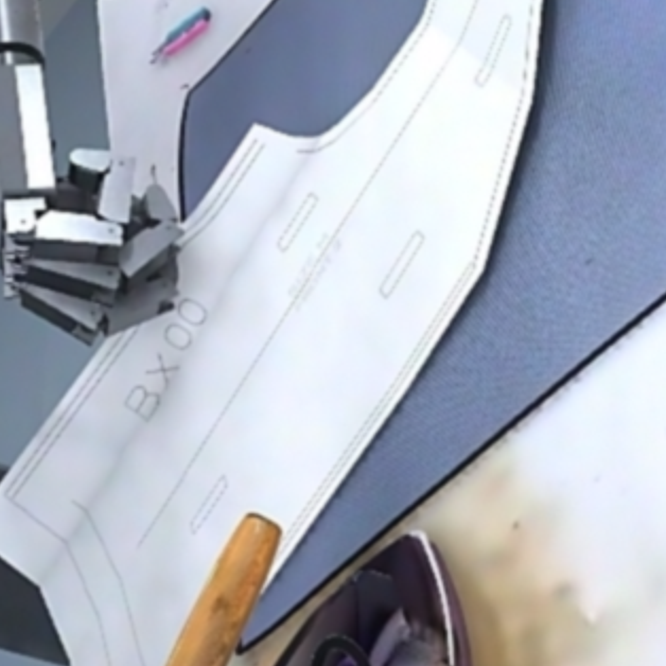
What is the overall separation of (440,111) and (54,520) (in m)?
0.421

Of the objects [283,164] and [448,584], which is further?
[283,164]

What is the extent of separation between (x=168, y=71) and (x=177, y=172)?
14.4 cm

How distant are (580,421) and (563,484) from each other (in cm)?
3.1

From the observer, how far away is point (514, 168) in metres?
0.743

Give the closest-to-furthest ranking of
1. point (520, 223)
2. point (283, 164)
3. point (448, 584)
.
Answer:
point (448, 584) < point (520, 223) < point (283, 164)

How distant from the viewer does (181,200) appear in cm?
105.5

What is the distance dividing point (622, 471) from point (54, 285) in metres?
0.389

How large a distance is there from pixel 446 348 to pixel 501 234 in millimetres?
69

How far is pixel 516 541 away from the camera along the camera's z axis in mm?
645

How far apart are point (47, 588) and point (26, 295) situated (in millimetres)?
253

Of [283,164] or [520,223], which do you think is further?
[283,164]

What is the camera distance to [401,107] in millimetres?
829

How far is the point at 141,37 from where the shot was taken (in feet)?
4.224

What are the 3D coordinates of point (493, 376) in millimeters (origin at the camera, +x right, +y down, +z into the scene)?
(82, 22, 695)

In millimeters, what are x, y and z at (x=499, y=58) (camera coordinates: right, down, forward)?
(95, -157, 759)

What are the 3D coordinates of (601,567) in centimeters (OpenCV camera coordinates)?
(11.6, 10.2, 59.9)

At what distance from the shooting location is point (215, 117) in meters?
1.076

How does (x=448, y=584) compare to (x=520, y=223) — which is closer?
(x=448, y=584)

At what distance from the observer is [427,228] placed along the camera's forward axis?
2.526ft

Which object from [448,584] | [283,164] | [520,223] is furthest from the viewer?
[283,164]

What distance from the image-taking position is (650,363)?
0.618 m

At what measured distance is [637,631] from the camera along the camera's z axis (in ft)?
1.877
